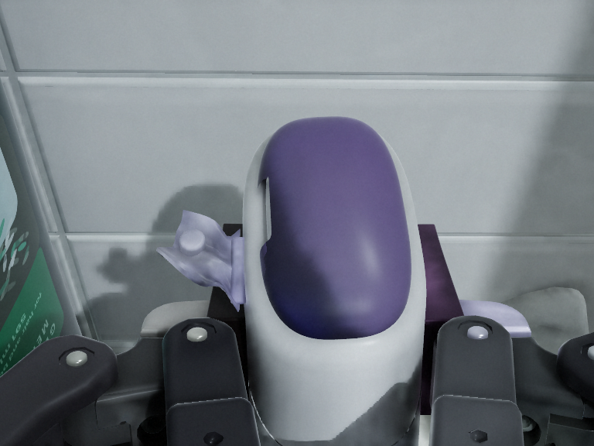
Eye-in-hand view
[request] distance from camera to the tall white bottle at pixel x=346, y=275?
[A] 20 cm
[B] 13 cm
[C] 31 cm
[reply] [B]
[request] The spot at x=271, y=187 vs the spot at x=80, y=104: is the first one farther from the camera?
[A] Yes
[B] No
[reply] [B]
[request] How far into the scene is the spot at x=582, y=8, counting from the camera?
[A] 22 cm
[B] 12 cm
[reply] [A]
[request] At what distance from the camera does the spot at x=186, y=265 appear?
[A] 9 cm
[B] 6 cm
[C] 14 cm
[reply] [C]
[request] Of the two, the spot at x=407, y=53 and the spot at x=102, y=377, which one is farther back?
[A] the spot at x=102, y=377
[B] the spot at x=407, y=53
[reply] [B]
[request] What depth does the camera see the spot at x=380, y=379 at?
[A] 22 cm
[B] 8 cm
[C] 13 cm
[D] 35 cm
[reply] [C]
